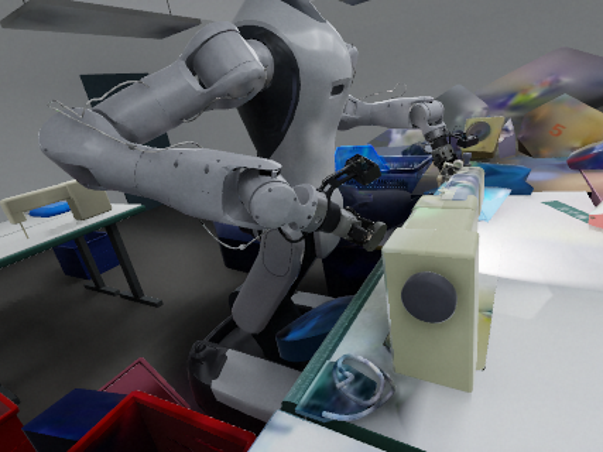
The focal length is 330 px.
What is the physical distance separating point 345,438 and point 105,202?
210.4 cm

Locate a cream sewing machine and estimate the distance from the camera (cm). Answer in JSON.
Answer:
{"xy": [452, 212], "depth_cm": 54.9}

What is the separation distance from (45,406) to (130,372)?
73.6 centimetres

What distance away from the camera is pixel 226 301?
2.221 m

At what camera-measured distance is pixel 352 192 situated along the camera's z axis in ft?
5.310

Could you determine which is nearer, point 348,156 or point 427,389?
point 427,389

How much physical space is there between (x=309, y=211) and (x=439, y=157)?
2.663 ft

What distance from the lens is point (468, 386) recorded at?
1.572 feet

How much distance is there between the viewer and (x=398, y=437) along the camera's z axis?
44.8 centimetres

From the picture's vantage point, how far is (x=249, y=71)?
59.2 cm

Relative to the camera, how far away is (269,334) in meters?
1.184

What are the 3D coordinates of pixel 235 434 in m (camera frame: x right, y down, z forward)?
(-0.134, 0.423, 0.676)

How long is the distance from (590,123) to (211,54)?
5.836ft

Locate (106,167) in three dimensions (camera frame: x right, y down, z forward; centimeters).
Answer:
(-29.6, -8.9, 51.2)

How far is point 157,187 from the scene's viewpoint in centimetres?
50.8

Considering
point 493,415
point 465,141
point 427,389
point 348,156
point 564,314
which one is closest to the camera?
point 493,415

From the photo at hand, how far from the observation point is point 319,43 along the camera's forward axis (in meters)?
0.707

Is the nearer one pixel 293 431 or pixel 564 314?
pixel 293 431
